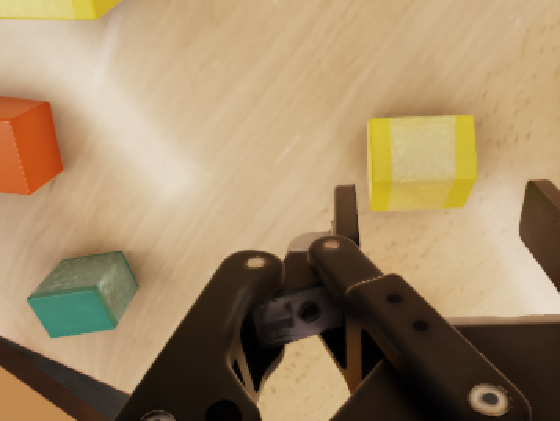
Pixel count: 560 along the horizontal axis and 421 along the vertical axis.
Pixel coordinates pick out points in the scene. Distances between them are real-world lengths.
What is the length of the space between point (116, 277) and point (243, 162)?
0.085m

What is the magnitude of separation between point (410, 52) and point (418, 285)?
11.8 cm

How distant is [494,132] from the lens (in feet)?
0.661

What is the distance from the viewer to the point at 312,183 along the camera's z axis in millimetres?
223

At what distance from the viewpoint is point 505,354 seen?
78 millimetres

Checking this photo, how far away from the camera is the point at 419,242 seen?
0.230m

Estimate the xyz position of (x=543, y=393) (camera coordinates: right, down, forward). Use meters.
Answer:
(0.043, 0.030, 0.069)

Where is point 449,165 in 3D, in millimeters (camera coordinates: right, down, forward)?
(66, -17, 174)

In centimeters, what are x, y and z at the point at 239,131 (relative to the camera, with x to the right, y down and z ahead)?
(-1.6, -3.5, 21.6)

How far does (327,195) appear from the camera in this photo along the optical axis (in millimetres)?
225

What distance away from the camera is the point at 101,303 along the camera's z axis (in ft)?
0.739

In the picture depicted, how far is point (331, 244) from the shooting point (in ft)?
0.369

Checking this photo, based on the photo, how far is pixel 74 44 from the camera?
209 mm

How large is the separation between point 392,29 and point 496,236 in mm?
112

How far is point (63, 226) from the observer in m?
0.249
